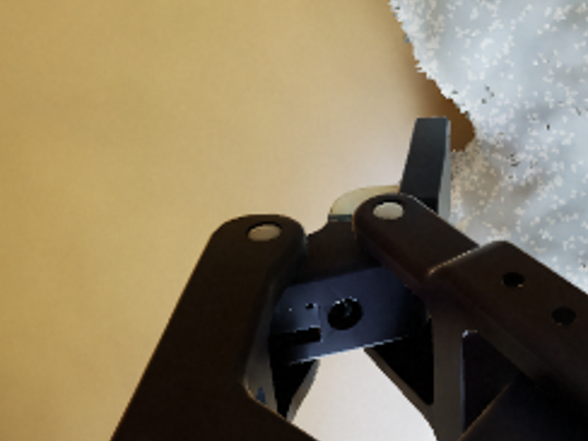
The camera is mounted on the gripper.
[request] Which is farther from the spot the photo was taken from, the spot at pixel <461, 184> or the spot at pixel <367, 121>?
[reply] the spot at pixel <367, 121>
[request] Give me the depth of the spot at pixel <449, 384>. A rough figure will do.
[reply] approx. 10cm
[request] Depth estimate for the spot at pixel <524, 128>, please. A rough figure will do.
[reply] approx. 15cm
